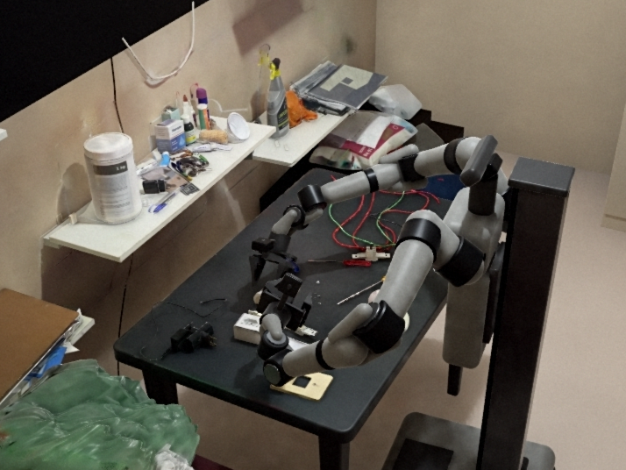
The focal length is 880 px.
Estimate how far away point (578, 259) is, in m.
3.758
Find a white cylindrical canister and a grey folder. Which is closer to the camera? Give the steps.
White cylindrical canister: pixel (119, 200), depth ≈ 235.4 cm
Grey folder: pixel (340, 84), depth ≈ 356.8 cm
Comparison: 235.4 < 356.8
Answer: white cylindrical canister
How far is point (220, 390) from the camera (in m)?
2.005
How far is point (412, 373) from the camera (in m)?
3.120
